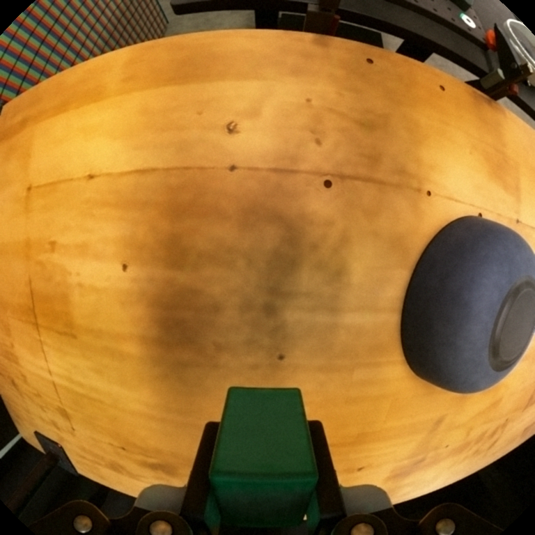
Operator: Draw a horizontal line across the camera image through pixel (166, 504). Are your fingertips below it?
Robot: no
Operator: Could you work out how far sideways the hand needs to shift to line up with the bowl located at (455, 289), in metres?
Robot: right: 0.128
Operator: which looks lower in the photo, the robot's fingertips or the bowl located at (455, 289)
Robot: the robot's fingertips
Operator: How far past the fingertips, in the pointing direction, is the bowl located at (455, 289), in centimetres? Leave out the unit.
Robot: 6.6
